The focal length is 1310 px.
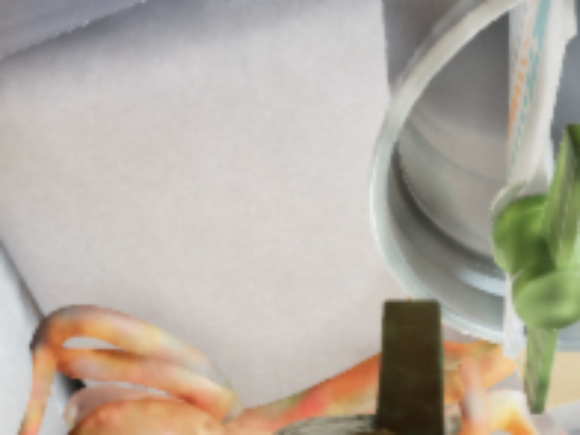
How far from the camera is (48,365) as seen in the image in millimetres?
1088

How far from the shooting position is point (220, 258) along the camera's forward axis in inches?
45.10

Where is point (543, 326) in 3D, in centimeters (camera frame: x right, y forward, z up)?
(4.2, 21.8, -1.8)

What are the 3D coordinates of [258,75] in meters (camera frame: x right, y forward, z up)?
(-0.023, 1.020, 0.108)

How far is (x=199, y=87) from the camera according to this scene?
1.02m

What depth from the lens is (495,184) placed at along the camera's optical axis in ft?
0.95

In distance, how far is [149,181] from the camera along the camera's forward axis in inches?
42.71

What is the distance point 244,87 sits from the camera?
1.03 m

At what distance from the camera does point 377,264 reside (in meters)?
1.16

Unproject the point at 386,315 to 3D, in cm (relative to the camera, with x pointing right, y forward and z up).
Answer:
(1.2, 15.7, -1.2)

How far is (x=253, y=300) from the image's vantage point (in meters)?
1.18

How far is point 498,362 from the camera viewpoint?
116.5 centimetres
